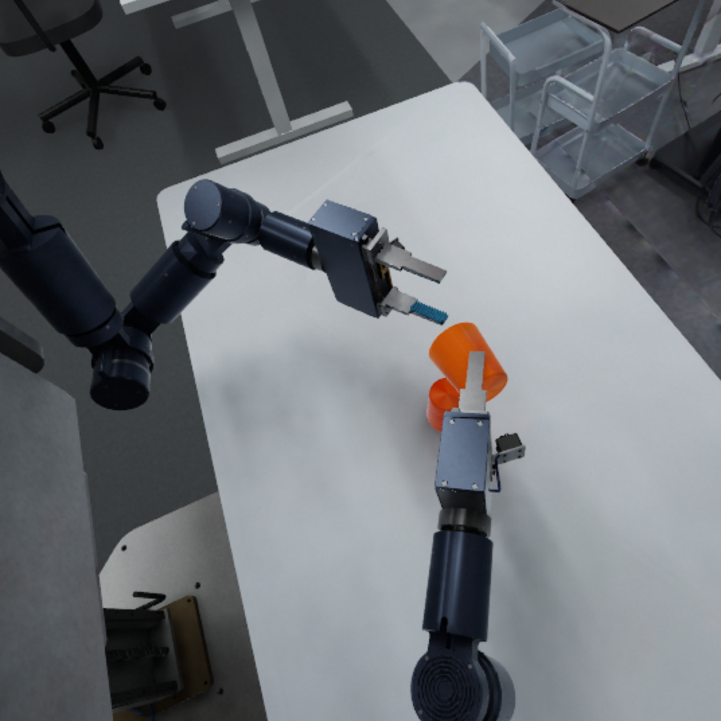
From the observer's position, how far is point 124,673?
79.9cm

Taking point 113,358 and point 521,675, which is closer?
point 521,675

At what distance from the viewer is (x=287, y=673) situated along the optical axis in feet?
2.108

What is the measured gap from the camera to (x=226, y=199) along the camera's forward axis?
62.6cm

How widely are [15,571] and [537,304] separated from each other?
78.9 centimetres

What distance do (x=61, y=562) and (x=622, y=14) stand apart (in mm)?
1739

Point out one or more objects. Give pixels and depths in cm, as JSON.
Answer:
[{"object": "orange cup", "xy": [458, 338], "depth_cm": 54.5}]

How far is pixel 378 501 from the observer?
2.396ft

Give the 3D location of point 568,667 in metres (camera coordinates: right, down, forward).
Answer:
(0.263, 0.388, 0.588)

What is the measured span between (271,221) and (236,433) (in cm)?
36.0

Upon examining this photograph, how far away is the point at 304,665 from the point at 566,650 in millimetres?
344

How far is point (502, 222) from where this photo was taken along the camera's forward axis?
0.950 m

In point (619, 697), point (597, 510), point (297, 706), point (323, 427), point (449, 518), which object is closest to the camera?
point (449, 518)

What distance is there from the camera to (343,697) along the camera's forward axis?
61.7 centimetres

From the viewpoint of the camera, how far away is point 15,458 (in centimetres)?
36.2

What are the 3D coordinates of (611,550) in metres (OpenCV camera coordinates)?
(0.347, 0.262, 0.641)

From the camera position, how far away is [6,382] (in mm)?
389

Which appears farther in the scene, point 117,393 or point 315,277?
point 315,277
